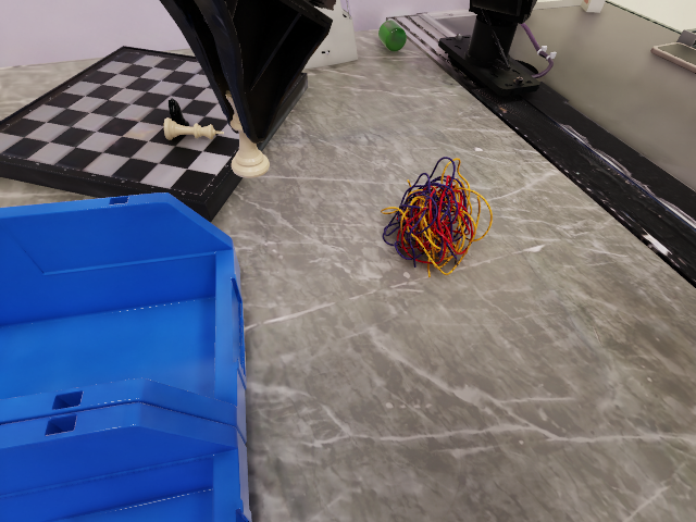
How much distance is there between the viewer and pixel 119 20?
27.73 inches

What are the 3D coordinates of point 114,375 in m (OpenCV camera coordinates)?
(-0.177, 0.087, 0.305)

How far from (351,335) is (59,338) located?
23.6 cm

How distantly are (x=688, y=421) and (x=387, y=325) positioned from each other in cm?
23.2

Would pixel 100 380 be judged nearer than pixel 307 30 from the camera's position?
No

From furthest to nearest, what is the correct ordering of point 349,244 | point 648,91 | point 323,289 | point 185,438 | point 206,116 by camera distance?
1. point 648,91
2. point 206,116
3. point 349,244
4. point 323,289
5. point 185,438

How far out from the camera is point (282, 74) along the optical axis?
240 millimetres

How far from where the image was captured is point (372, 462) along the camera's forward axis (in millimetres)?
273

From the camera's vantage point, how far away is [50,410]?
7.04 inches

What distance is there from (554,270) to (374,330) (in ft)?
0.628

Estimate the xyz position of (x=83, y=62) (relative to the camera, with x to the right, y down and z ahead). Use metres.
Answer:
(-0.436, -0.327, 0.663)

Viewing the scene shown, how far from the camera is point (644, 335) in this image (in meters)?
0.346

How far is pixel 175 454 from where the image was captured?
21.0 centimetres

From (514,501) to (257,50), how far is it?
314 mm

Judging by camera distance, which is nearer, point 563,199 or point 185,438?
point 185,438

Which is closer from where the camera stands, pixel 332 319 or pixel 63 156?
pixel 332 319

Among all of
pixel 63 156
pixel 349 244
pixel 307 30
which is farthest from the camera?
pixel 63 156

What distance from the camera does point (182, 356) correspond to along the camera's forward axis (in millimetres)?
317

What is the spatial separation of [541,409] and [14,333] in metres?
0.418

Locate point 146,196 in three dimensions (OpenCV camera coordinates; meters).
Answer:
(-0.138, -0.044, 0.276)

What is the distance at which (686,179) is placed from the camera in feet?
1.599

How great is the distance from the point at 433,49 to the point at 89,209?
676 mm

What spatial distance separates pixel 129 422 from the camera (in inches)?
6.97
